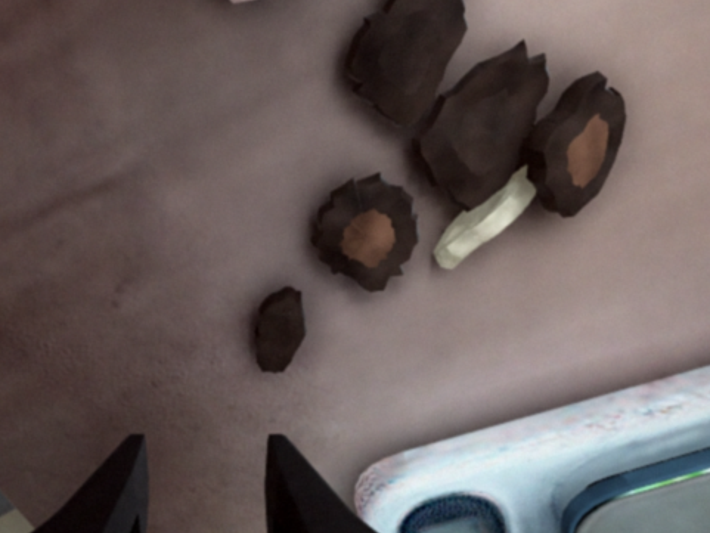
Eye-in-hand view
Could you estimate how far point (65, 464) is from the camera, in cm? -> 16.4 centimetres
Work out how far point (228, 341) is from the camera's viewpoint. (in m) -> 0.158 metres
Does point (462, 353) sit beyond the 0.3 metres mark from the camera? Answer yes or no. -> no
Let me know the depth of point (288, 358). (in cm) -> 15.6 centimetres
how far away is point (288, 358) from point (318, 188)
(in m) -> 0.043 metres
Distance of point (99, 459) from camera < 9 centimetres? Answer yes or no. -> no
